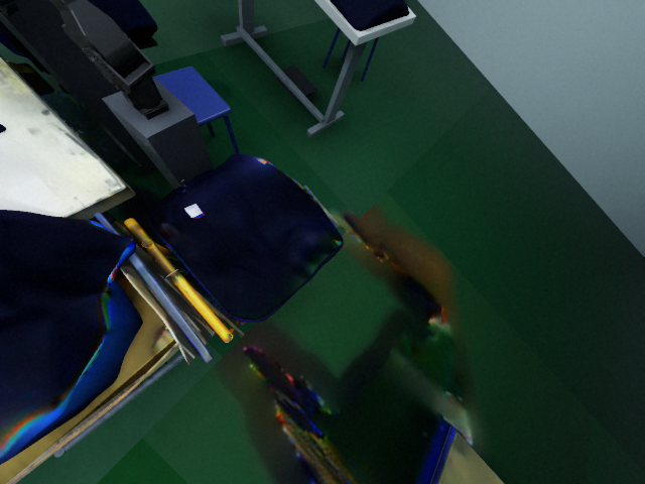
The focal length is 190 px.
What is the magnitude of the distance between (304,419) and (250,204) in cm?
115.4

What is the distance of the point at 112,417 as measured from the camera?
2.664 ft

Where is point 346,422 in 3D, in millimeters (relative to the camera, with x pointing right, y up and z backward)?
(134, -1024, -1078)

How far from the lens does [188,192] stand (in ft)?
2.037

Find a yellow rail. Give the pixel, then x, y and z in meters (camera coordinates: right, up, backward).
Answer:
(181,283), at (-0.354, -0.105, -0.480)

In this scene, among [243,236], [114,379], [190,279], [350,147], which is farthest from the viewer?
[350,147]

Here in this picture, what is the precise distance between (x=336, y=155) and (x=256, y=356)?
4.890 feet

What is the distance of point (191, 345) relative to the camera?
42.5cm

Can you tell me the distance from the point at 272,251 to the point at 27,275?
0.465 metres

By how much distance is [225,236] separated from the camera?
0.617 m

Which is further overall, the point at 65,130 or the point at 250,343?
the point at 250,343

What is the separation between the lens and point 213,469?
0.866 metres

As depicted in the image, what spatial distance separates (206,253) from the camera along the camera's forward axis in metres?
0.576

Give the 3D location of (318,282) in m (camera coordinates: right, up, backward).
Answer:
(-0.023, -0.265, -1.236)

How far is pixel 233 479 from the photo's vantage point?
2.880 feet

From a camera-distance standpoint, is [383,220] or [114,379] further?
[383,220]

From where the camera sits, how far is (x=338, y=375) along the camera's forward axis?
3.703 ft

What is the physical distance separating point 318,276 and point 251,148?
39.47 inches
